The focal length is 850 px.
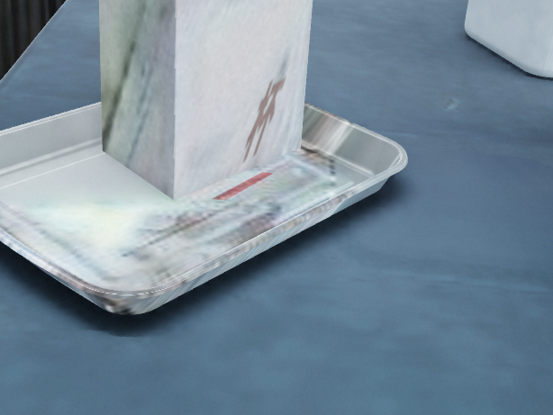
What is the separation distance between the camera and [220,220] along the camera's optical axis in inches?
19.98

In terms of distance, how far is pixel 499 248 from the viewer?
20.29 inches

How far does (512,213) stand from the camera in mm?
551

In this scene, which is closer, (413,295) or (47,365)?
(47,365)

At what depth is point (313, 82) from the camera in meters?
0.70

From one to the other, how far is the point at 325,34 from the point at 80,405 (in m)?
0.51

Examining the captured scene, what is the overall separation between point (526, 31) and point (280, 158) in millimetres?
288

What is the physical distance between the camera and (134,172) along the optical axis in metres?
0.55

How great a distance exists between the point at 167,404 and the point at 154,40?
213 mm

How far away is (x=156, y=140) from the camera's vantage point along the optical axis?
0.52m

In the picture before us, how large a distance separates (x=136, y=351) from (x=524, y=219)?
26.9 centimetres

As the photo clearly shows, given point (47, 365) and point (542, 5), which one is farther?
point (542, 5)

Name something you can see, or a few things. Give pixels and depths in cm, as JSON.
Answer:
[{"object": "silver metal tray", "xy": [58, 204], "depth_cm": 50.5}]

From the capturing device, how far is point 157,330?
1.379 ft

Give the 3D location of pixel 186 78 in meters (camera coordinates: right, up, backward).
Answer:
(-0.052, 0.074, -0.488)

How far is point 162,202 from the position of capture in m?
0.52

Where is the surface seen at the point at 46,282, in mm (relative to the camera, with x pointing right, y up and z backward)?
(-122, -40, -444)
